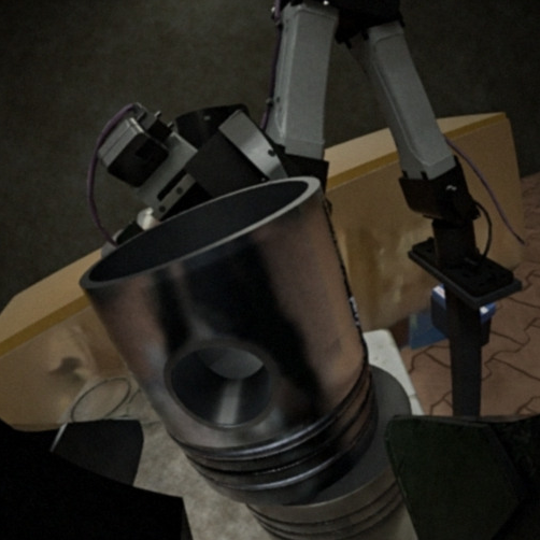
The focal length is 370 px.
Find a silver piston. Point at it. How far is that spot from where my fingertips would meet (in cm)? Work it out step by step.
Where the fingertips would meet: at (263, 418), depth ≈ 11.9 cm
Silver piston: at (259, 391), depth ≈ 13.6 cm
Forward = object depth - fingertip depth = 13.6 - 11.9 = 1.7 cm
Right of the fingertips ≈ -0.1 cm
Down from the fingertips ≈ -0.5 cm
Total distance = √(forward² + right² + down²) = √(1.7² + (-0.1)² + (-0.5)²) = 1.8 cm
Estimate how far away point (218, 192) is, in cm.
27.5
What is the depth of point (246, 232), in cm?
10.3
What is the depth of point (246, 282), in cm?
10.7
